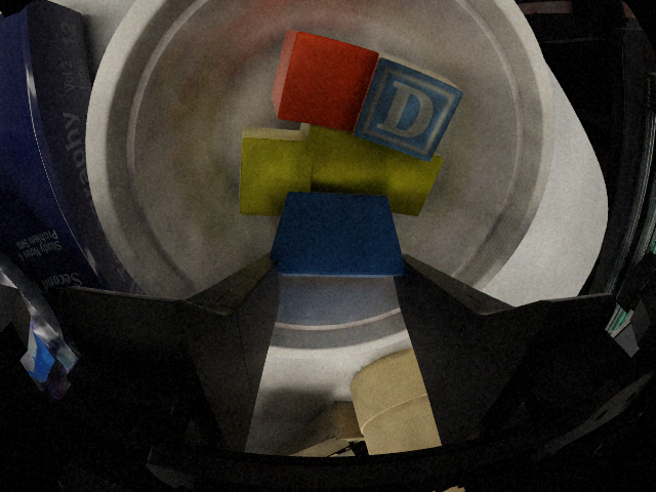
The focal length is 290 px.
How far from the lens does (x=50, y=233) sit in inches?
2.94

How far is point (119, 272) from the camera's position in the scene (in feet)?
0.348

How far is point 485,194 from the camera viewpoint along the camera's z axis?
108 millimetres

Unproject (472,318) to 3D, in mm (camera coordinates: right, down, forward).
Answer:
(34, 17, 61)

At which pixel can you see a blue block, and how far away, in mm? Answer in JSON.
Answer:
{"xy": [308, 244], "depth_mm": 97}

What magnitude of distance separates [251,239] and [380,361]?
0.531ft

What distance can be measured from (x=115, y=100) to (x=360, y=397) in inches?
9.92

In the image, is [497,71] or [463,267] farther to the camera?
[463,267]

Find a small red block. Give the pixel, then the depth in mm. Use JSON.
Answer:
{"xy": [330, 93], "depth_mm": 84}

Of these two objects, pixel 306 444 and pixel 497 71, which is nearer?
pixel 497 71

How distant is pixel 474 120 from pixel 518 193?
0.035m

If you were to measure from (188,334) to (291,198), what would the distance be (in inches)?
2.67

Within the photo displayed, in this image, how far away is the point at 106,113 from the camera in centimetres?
5.1

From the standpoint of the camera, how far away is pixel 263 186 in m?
0.100

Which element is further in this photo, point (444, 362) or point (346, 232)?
point (346, 232)

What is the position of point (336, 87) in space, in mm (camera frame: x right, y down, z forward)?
(3, -51, 83)

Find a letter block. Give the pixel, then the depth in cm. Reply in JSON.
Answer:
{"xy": [409, 114], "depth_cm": 8.5}

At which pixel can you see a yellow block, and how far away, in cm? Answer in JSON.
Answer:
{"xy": [261, 152], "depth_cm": 9.3}

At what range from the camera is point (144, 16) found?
4.1 centimetres

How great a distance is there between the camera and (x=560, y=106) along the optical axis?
0.428ft

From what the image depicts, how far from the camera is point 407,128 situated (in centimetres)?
8.8
